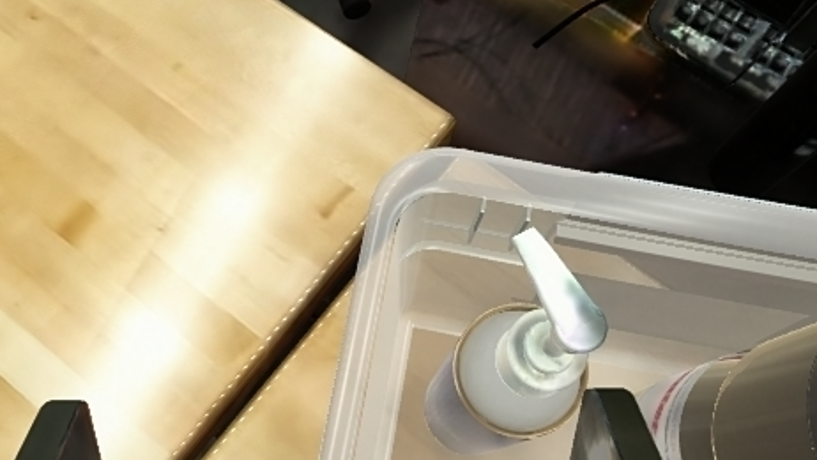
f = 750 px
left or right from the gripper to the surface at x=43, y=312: Left
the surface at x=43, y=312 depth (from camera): 42.3 cm
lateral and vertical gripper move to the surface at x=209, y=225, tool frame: 7.8 cm to the left; 12.4 cm down
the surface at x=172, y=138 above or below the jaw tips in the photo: Above
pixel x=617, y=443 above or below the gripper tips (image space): Below
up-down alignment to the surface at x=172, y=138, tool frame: 8.8 cm down
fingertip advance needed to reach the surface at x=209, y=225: 27.4 cm
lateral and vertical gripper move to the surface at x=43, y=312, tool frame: 16.9 cm to the left; 15.8 cm down
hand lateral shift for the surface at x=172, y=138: 10.4 cm to the left
